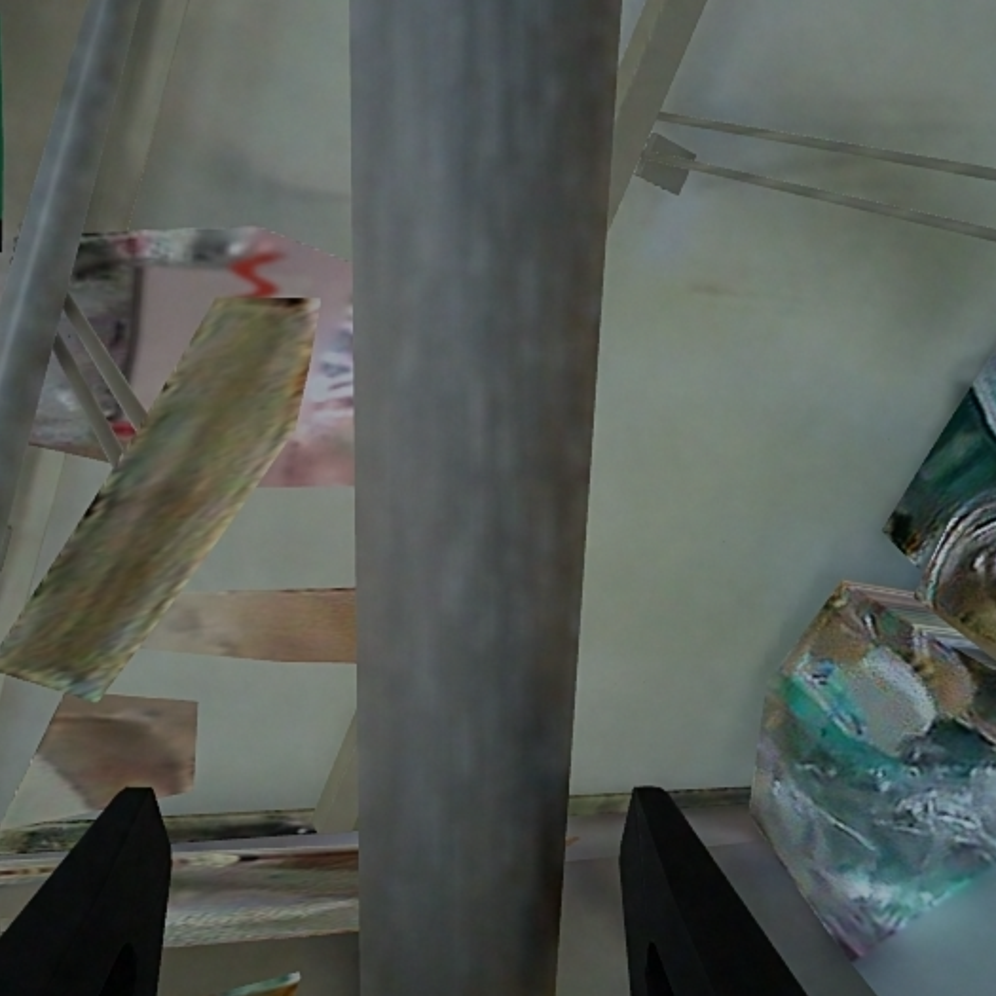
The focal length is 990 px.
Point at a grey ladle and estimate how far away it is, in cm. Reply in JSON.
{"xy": [473, 885], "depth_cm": 8.6}
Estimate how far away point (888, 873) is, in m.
0.796
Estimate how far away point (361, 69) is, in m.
0.062
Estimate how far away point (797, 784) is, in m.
0.853
